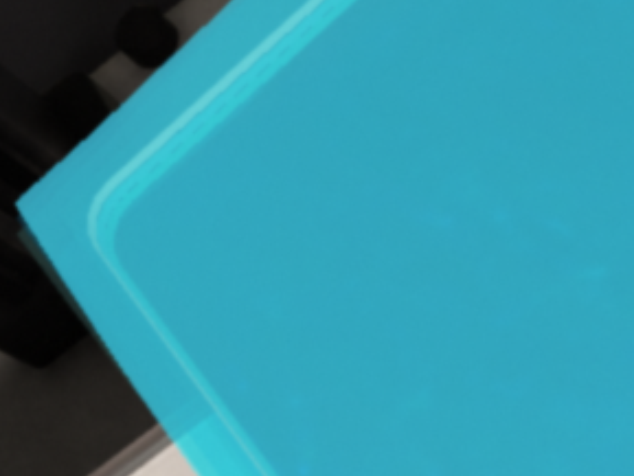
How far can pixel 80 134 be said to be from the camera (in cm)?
108.1

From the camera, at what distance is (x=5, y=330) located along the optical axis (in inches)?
41.95

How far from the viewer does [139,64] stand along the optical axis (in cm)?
117.7

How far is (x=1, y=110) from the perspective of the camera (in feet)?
3.108

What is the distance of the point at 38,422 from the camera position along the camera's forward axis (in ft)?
3.674

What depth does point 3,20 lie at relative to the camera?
1507 mm

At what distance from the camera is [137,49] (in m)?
1.156
